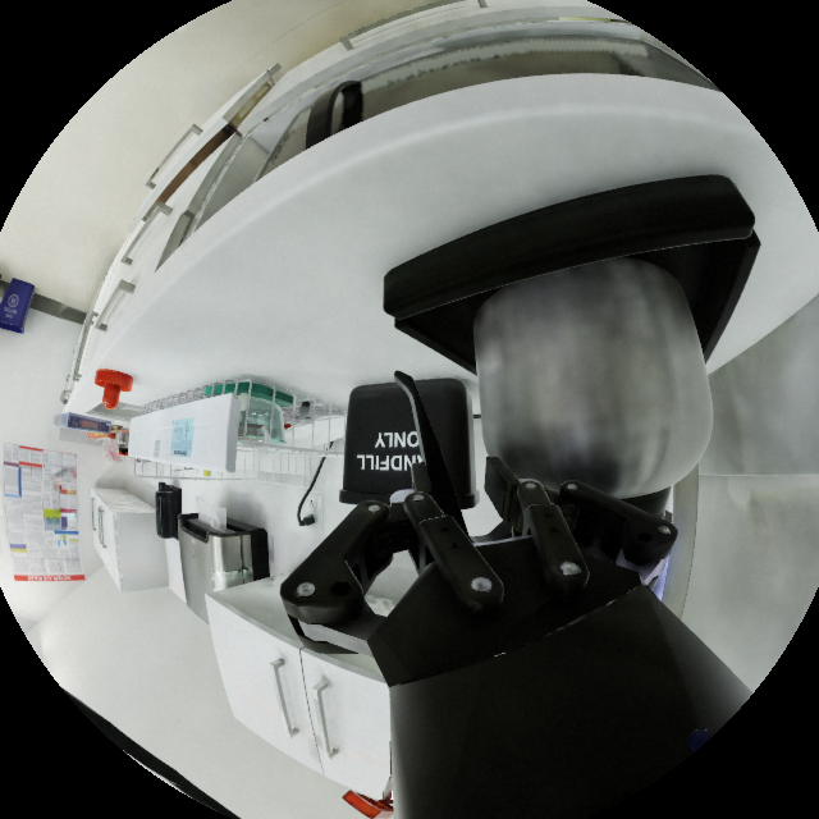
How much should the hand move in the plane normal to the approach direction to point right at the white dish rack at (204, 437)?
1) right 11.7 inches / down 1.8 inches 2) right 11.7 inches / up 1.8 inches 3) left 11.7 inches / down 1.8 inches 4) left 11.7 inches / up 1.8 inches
3

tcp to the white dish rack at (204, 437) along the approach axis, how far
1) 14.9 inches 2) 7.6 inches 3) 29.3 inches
2

